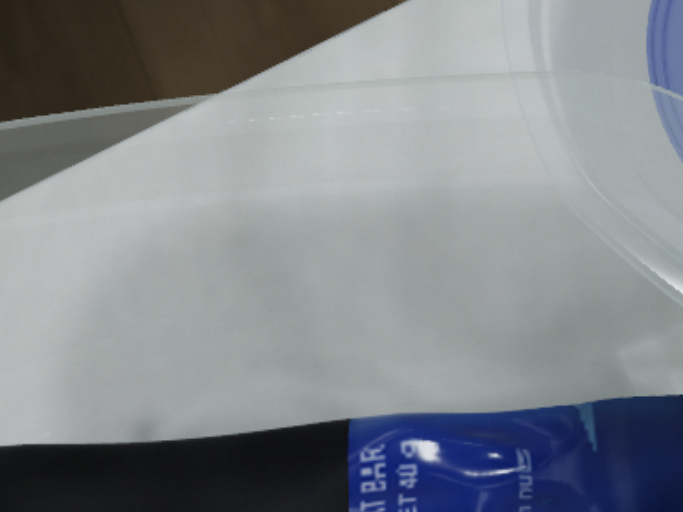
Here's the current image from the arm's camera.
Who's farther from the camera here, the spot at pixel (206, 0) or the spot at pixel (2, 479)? the spot at pixel (206, 0)
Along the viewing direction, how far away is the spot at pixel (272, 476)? 22.1 cm
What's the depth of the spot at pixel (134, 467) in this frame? 22.9 cm
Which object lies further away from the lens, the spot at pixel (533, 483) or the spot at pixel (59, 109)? the spot at pixel (59, 109)
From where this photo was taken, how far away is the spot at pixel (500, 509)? 21.1 cm
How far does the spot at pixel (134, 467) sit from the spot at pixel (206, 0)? 113.6 cm
